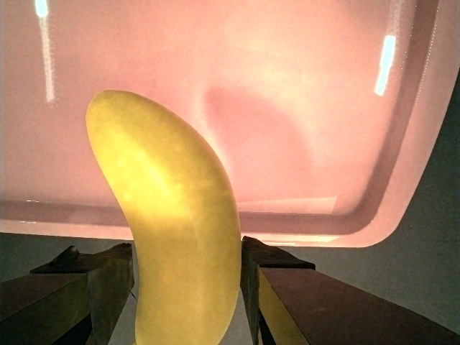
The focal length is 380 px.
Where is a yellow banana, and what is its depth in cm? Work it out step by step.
Location: (202, 277)
Edges: (128, 224), (236, 201)
Span in pixels = sqrt((236 - 128)**2 + (224 - 201)**2) = 110 px
Real span ~ 2.7 cm
Distance from the camera = focal length * real span / span in pixels = 380 * 2.7 / 110 = 9.3 cm
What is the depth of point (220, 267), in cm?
9.2
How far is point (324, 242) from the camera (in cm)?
16.6
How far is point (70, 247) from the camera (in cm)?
8.6
